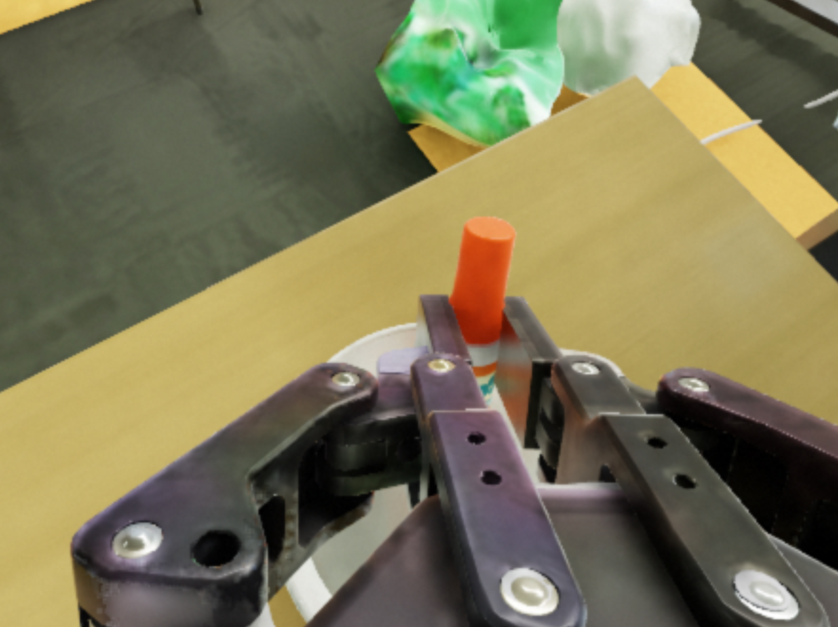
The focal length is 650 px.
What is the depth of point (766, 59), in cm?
137.3
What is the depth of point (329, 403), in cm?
10.9
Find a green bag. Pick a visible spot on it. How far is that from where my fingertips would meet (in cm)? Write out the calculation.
Where the fingertips would meet: at (468, 331), depth ≈ 17.0 cm
Green bag: at (500, 33), depth ≈ 115.2 cm
Forward = object depth - fingertip depth = 115.2 - 17.0 = 98.2 cm
Right of the fingertips ≈ 21.0 cm
Down from the fingertips ≈ -42.3 cm
Total distance = sqrt(forward^2 + right^2 + down^2) = sqrt(98.2^2 + 21.0^2 + (-42.3)^2) = 109.0 cm
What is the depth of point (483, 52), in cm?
113.2
